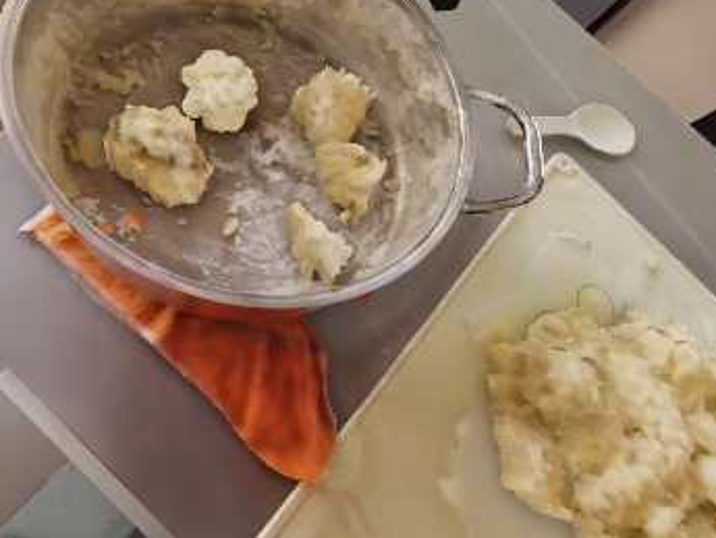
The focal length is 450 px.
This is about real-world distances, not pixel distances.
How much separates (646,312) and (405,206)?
0.923ft

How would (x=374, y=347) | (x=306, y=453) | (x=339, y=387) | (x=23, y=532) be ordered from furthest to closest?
(x=23, y=532), (x=374, y=347), (x=339, y=387), (x=306, y=453)

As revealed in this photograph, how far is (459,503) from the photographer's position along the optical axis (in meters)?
0.360

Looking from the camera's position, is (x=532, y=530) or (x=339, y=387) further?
(x=532, y=530)

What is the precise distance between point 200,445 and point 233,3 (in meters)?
0.385

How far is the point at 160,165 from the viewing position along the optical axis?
1.037 ft

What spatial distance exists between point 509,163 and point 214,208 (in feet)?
1.041

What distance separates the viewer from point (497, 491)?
376 mm

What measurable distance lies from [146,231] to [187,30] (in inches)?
7.99

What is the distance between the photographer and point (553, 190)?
51.0 centimetres

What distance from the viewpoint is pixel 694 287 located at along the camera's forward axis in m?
0.549

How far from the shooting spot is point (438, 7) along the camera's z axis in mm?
322

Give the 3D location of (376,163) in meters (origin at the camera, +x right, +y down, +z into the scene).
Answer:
(0.010, -0.087, 0.371)

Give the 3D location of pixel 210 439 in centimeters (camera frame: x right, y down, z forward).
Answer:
(-10.5, 11.8, 29.7)

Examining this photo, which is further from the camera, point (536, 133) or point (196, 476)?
point (536, 133)

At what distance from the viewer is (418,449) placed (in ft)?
1.176

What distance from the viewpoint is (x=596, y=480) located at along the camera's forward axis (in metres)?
0.377
